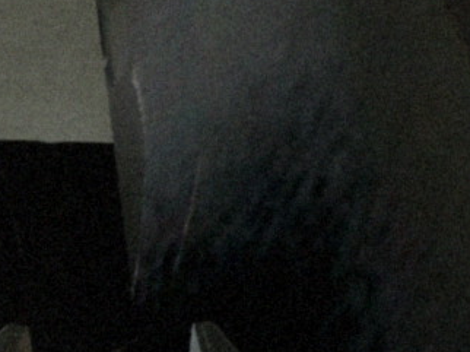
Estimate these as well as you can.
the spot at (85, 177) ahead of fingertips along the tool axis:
0.251m
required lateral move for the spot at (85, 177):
left
